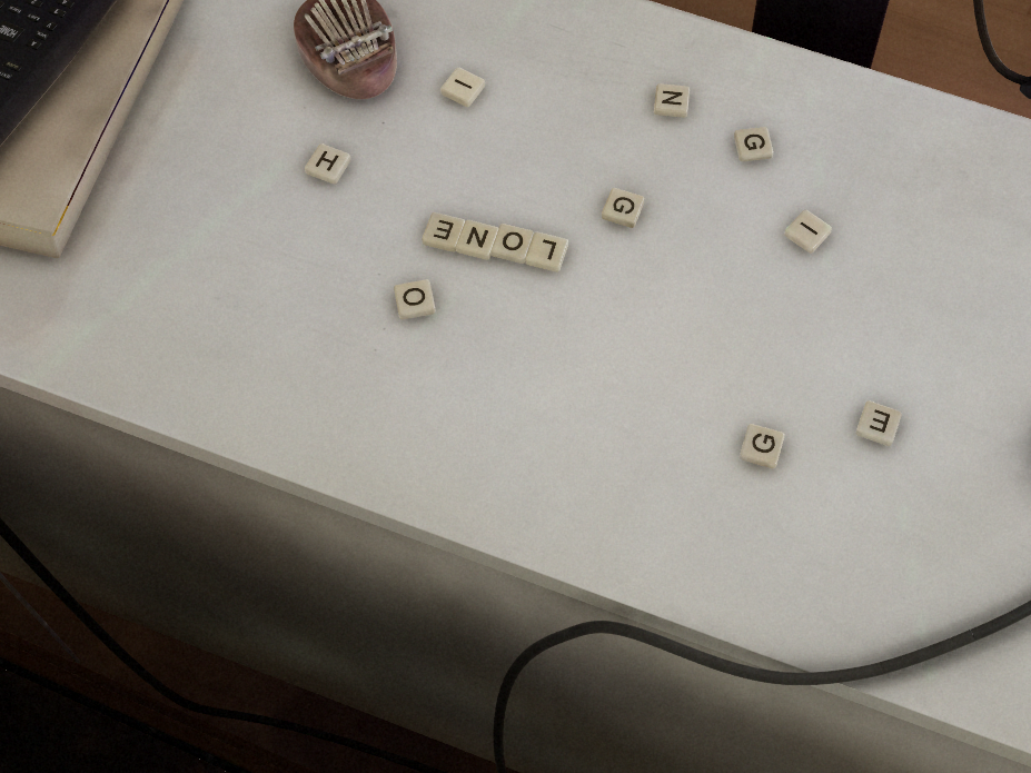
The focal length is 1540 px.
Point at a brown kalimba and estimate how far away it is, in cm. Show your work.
Position in the image: (331, 33)
Endpoints: (300, 56), (393, 32)
Size in pixels = √((393 − 300)² + (56 − 32)²) = 96 px
Physical size ≈ 5.5 cm
Depth = focal length × physical size / size in pixels = 1540 × 5.5 / 96 = 88.2 cm
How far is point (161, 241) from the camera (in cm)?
82.4
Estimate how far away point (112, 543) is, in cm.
103.7
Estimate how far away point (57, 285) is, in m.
0.809
